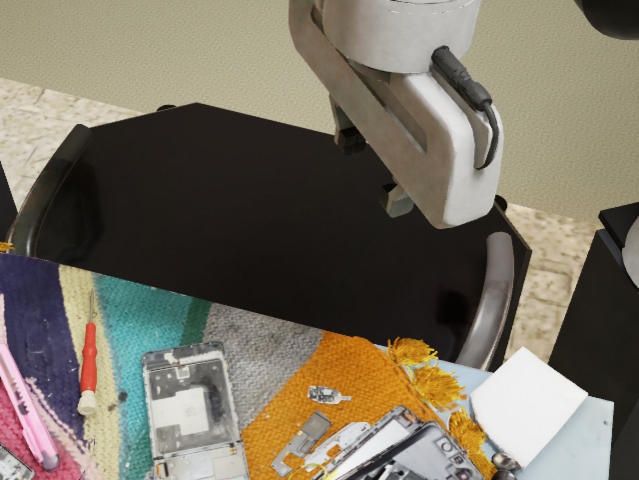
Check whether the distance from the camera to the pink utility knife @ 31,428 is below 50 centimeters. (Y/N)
N
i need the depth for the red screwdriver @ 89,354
81.9 centimeters
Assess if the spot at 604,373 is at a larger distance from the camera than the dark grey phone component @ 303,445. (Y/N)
Y
